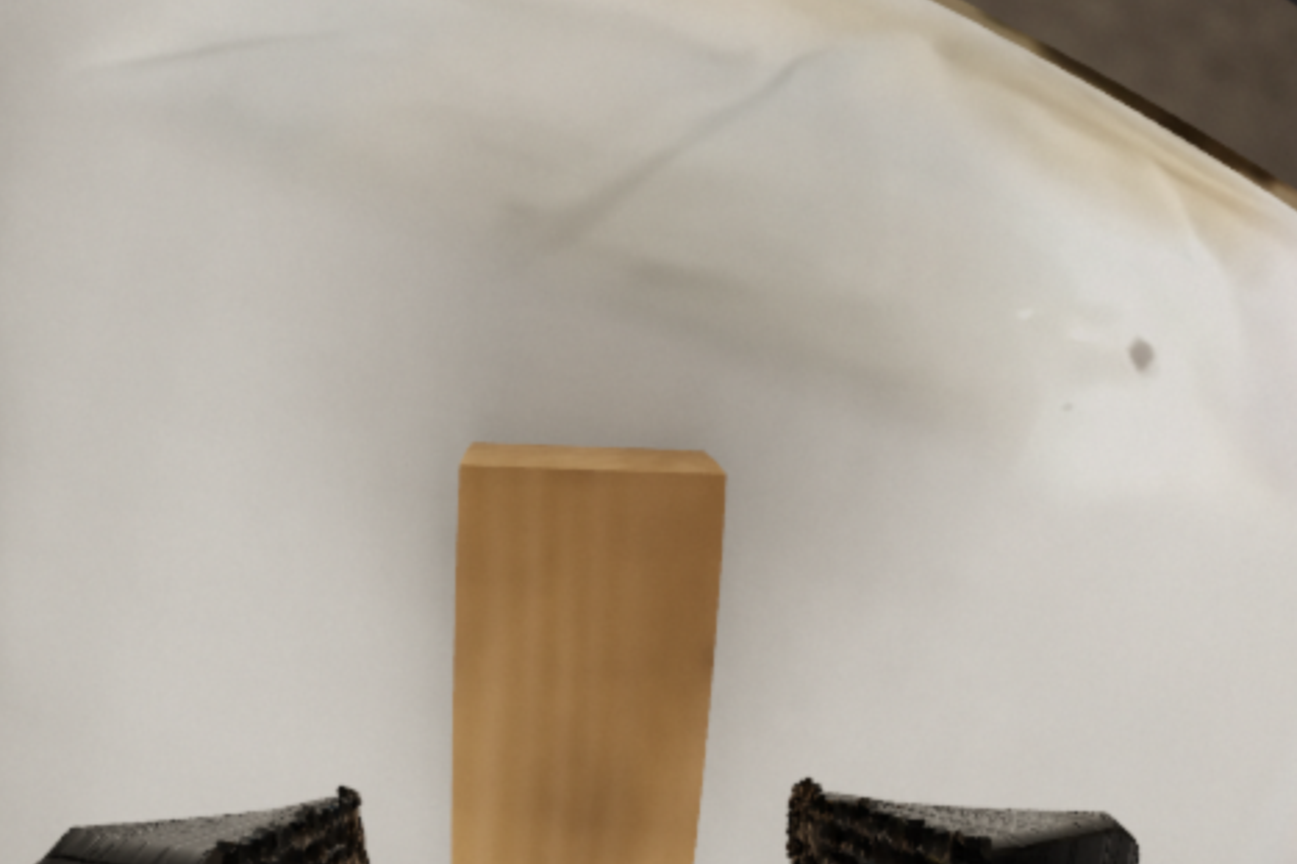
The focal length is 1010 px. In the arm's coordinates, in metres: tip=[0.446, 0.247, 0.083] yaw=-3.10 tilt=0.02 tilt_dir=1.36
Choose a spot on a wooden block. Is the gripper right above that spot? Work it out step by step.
Wooden block: at (579, 673)
Going straight down, the gripper lands at: (576, 768)
Error right in the picture ≈ 0.001 m
Error up in the picture ≈ 0.022 m
Picture right, in the arm's axes = (cos(yaw), sin(yaw)) = (cos(-3.10), sin(-3.10)) = (-0.999, -0.042)
Picture up, in the arm's axes = (-sin(yaw), cos(yaw)) = (0.042, -0.999)
Move = error right × picture right + error up × picture up = 0.001 × (-0.999, -0.042) + 0.022 × (0.042, -0.999) = (0.000, -0.022) m
New position = tip + move = (0.446, 0.247) + (0.000, -0.022) = (0.446, 0.225) m
Length of the move = √(0.000² + (-0.022)²) = 0.022 m
Lined up (within 0.02 m)? 0.022 ≥ 0.02, so no
